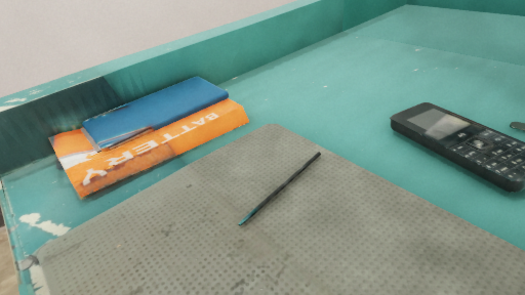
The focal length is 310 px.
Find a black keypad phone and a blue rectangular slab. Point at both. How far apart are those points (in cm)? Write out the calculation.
Black keypad phone: at (487, 146), depth ≈ 25.5 cm
Blue rectangular slab: at (126, 123), depth ≈ 34.5 cm
Offset in the image plane ≈ 33.8 cm
Depth offset = 34.5 - 25.5 = 9.0 cm
Straight-line distance = √(offset in the image plane² + depth offset²) = √(33.8² + 9.0²) = 35.0 cm
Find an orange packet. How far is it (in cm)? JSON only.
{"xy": [97, 173], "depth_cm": 29.1}
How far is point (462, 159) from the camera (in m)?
0.255
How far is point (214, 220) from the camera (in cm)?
25.2
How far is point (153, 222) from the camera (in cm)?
25.9
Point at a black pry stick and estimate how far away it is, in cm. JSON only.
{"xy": [269, 198], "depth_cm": 25.9}
